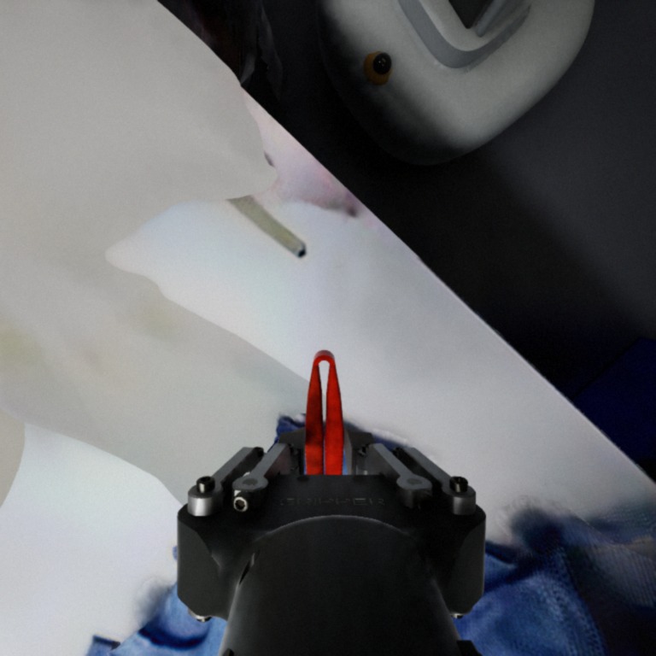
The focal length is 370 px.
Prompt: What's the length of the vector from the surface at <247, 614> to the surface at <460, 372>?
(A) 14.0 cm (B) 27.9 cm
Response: (B)

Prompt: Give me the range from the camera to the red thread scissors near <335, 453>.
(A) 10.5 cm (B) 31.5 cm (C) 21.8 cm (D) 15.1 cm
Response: (C)

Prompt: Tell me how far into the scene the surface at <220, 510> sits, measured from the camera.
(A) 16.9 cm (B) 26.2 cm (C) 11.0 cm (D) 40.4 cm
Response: (C)

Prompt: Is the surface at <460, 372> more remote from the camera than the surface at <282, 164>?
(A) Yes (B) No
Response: (A)

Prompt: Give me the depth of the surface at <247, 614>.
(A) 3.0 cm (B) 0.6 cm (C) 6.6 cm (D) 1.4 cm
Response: (C)

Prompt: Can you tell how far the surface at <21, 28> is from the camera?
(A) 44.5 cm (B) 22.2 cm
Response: (B)

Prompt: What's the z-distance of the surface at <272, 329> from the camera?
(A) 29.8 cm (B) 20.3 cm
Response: (A)

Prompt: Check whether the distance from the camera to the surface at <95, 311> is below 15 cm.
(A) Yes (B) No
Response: (B)

